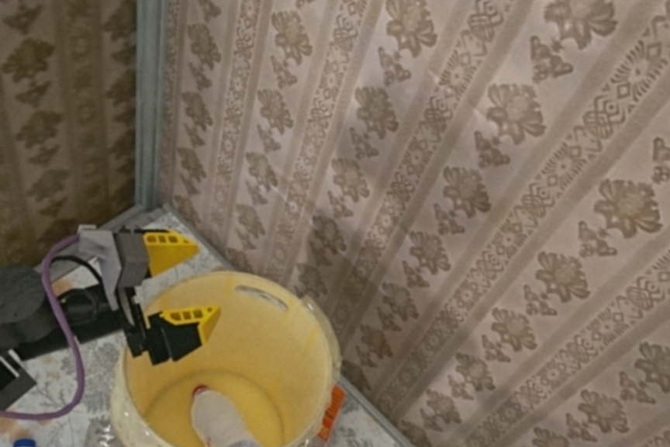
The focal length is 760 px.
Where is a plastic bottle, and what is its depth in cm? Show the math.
Pixel: (230, 424)
Opposite edges: (202, 440), (241, 415)
Size in pixels = √((241 − 202)² + (440 − 415)²) = 46 px
Real size ≈ 6.3 cm
Depth = focal length × real size ÷ size in pixels = 760 × 6.3 ÷ 46 = 104.1 cm
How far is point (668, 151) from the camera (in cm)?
65.3
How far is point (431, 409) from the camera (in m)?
1.172
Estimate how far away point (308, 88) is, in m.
0.937
